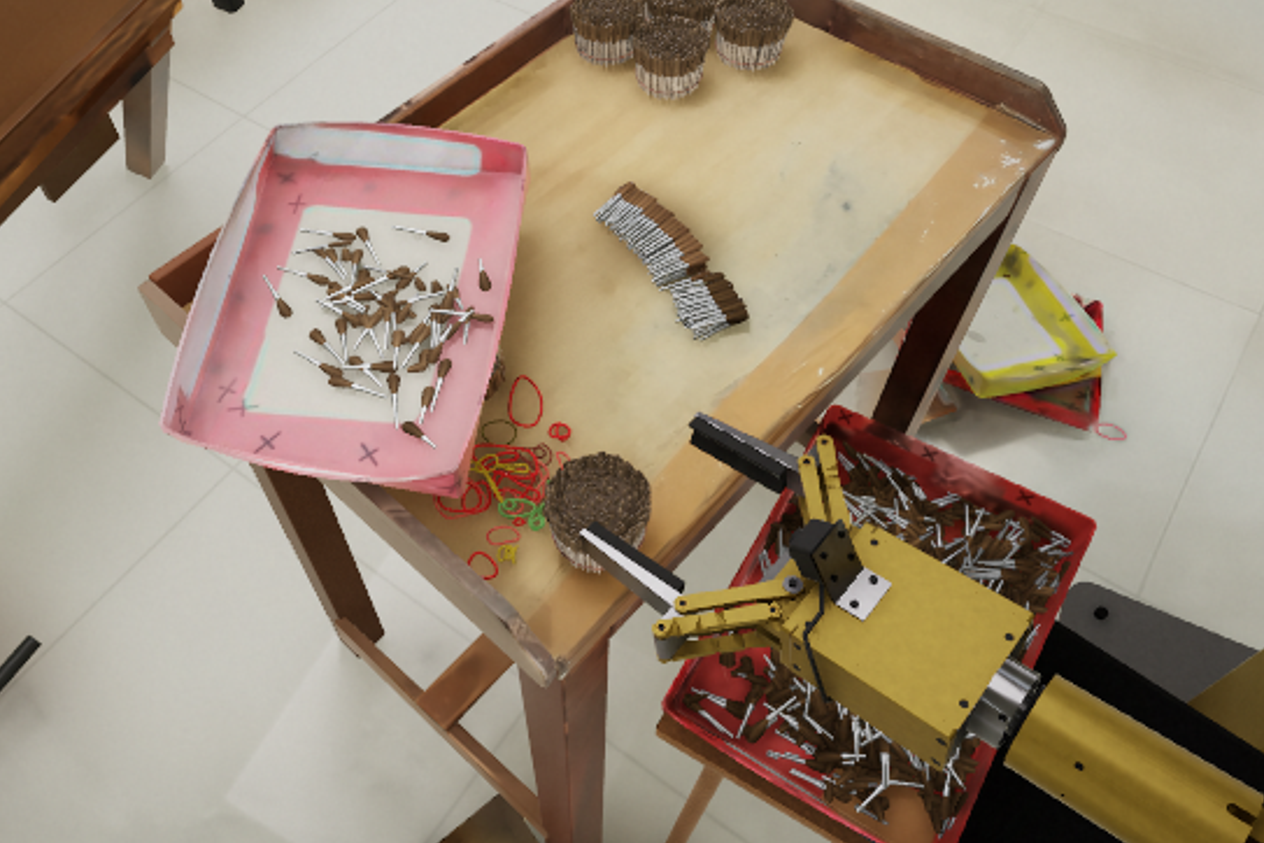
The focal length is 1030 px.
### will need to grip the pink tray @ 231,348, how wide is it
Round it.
Around 23 centimeters, I'd say.

